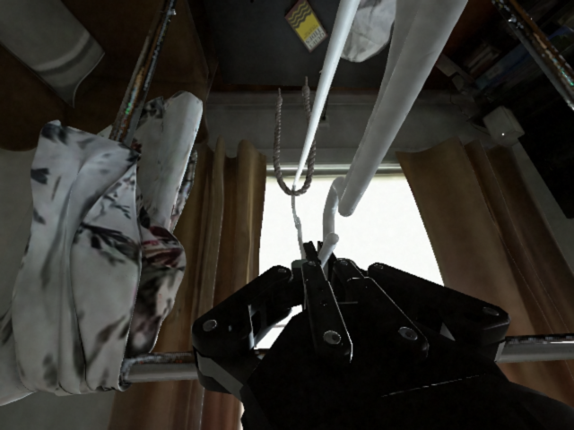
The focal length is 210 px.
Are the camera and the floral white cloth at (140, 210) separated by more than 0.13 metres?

Yes.

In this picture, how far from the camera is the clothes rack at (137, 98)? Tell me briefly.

The depth is 0.305 metres.

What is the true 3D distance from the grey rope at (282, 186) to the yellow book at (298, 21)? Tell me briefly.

Looks like 0.950 metres.

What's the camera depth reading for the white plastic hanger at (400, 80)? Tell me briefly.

Its depth is about 0.044 metres.

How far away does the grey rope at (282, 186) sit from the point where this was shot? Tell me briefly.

Somewhere near 0.371 metres.

